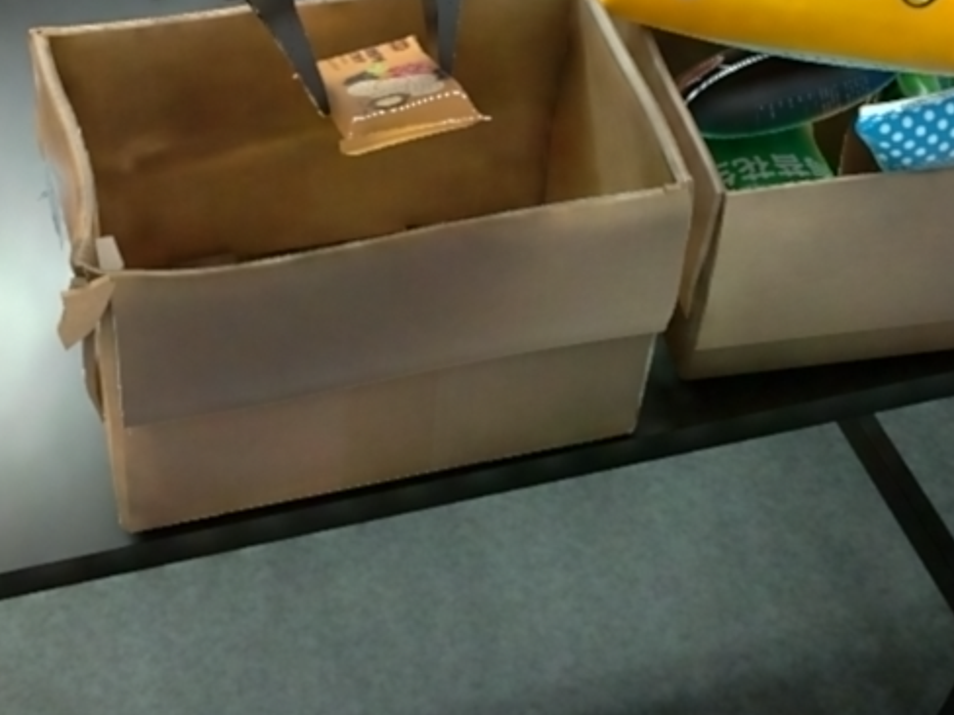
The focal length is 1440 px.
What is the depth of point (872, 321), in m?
0.754
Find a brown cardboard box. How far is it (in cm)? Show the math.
Location: (309, 268)
Endpoints: (70, 282), (693, 190)
Span in the image = √((693 − 70)² + (282 − 190)²) = 630 px
True span ≈ 27.0 cm
Distance from the camera = focal length × true span / span in the image = 1440 × 27.0 / 630 = 61.7 cm
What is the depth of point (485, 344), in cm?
66.9
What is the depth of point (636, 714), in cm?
136.1
